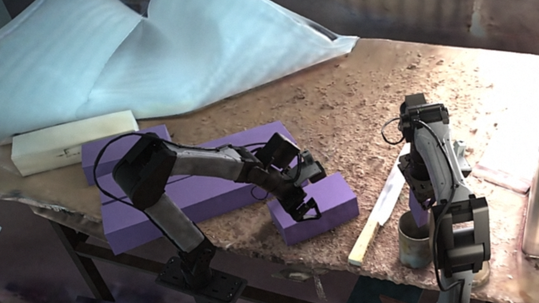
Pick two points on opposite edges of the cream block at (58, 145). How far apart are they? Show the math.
True size ≈ 34.7 cm
Opposite edges: (11, 158), (137, 126)
Size in pixels = √((137 − 11)² + (158 − 126)²) = 130 px
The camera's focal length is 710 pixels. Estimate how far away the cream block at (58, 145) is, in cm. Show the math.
Distance from the camera = focal length × true size ÷ size in pixels = 710 × 34.7 ÷ 130 = 189.5 cm
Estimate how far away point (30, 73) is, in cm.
203.2
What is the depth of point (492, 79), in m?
2.084
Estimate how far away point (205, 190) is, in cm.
179.4
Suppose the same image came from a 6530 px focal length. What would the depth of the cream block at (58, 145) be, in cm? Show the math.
Distance from the camera = focal length × true size ÷ size in pixels = 6530 × 34.7 ÷ 130 = 1743.0 cm
